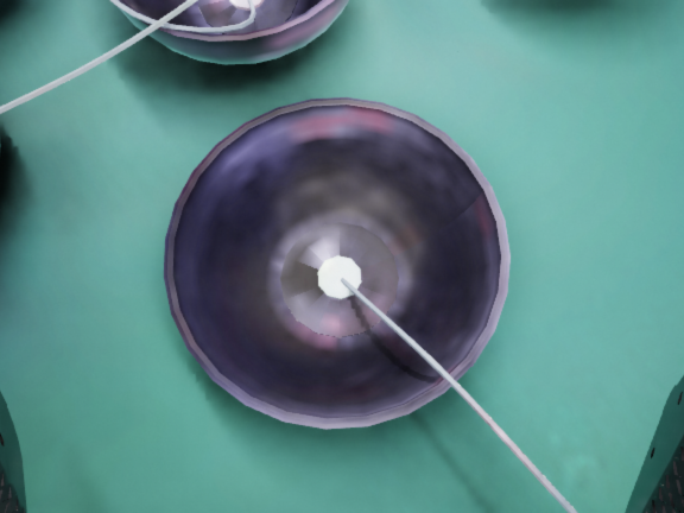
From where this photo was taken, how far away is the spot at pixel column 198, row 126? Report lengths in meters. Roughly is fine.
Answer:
Looks like 0.17 meters.
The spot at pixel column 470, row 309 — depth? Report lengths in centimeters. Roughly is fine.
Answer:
13 centimeters from the camera.
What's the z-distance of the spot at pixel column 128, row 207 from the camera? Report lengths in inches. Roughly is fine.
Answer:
Depth: 6 inches.
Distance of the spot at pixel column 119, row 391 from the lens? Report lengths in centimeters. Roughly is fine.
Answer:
15 centimeters.
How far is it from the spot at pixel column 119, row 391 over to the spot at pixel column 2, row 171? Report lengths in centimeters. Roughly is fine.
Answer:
I'd say 8 centimeters.
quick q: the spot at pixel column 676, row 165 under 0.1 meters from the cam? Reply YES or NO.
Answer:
NO
